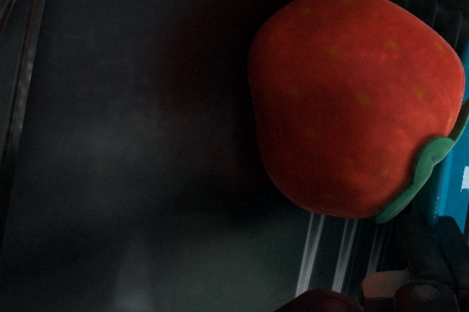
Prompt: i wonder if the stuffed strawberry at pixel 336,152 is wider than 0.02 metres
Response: yes

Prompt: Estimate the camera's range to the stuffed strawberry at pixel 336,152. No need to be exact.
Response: It's 14 centimetres away.

